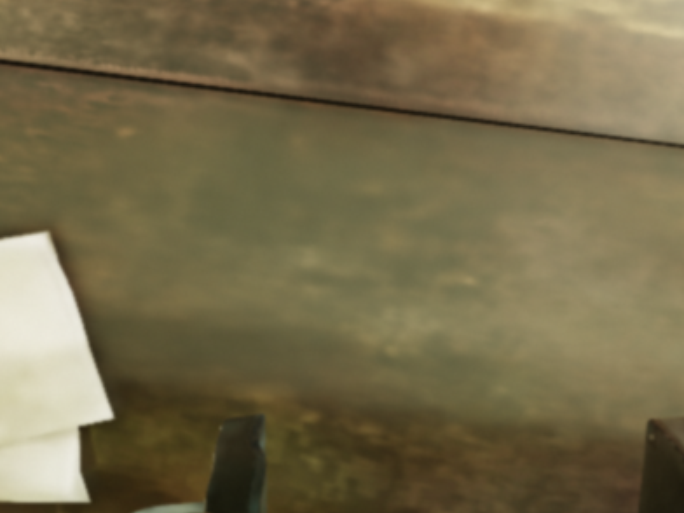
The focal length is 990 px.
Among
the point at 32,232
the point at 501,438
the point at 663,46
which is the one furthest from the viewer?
the point at 501,438

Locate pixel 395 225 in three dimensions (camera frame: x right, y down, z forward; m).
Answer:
(0.021, -0.012, 0.395)

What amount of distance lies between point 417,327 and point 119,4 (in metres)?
0.17

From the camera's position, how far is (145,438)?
429mm

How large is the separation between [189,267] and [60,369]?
0.07 meters

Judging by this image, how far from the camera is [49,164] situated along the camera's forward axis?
1.279 feet

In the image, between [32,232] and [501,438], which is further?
[501,438]

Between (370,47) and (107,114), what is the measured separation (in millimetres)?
105

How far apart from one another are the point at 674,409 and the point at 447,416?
0.09 meters

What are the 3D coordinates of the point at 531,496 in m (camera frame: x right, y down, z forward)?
(0.082, 0.105, 0.434)

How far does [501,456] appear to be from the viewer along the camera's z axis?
1.404 feet

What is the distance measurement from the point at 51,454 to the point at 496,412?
7.64 inches

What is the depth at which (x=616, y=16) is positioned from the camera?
1.211 feet

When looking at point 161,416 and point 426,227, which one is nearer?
point 426,227

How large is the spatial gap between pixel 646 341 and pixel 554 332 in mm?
38

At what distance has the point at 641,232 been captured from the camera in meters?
0.39

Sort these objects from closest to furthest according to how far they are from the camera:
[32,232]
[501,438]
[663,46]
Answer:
[663,46]
[32,232]
[501,438]

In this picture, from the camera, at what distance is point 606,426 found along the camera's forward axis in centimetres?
42.2

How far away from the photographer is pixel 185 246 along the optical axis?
0.40m

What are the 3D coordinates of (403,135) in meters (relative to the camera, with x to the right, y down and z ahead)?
(0.024, -0.047, 0.383)

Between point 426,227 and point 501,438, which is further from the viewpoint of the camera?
point 501,438

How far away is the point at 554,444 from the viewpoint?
1.395 feet

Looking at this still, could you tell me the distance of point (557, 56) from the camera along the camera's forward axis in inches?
14.71
